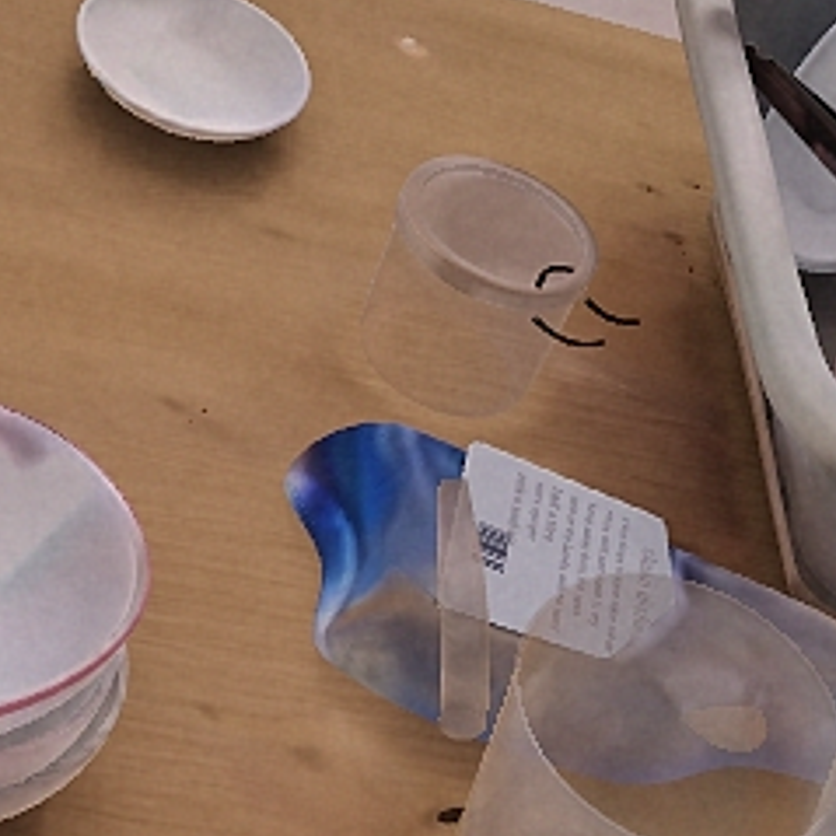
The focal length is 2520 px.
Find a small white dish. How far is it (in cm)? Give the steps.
Position in the image: (155, 26)
Edges: (82, 3), (298, 111)
Span in the image = √((298 − 82)² + (111 − 3)²) = 241 px
Real span ≈ 8.7 cm
Distance from the camera = focal length × real span / span in the image = 2520 × 8.7 / 241 = 91.0 cm
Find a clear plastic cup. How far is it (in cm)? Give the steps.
Position in the image: (418, 306)
Edges: (413, 401), (528, 171)
Span in the image = √((528 − 413)² + (401 − 171)²) = 257 px
Real span ≈ 8.9 cm
Distance from the camera = focal length × real span / span in the image = 2520 × 8.9 / 257 = 87.3 cm
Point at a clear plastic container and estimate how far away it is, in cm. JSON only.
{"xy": [589, 764], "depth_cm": 76.8}
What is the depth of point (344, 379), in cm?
87.1
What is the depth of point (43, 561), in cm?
69.5
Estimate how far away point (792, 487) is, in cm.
88.6
